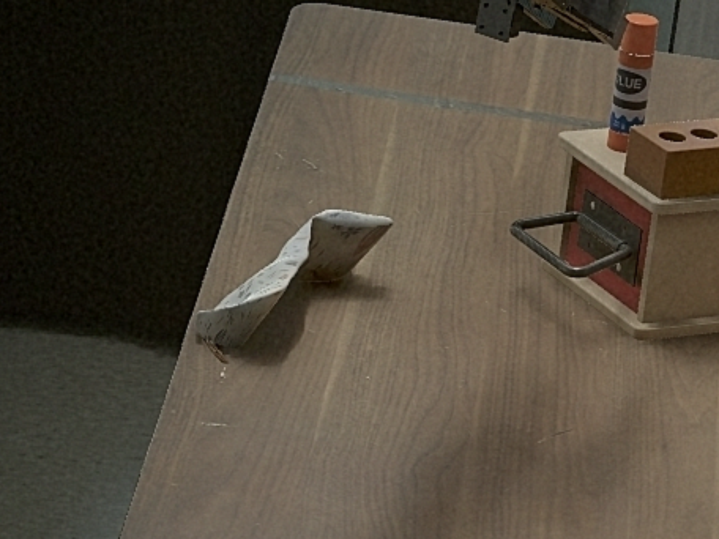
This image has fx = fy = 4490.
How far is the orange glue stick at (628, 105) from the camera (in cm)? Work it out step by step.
Physical span ≈ 7.8 cm
Endpoints: (622, 152), (636, 55)
Span in the image = √((636 − 622)² + (152 − 55)²) = 98 px
Depth = focal length × physical span ÷ span in the image = 4490 × 7.8 ÷ 98 = 357.4 cm
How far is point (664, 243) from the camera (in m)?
3.347
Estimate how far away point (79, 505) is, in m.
4.988
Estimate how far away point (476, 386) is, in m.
3.242
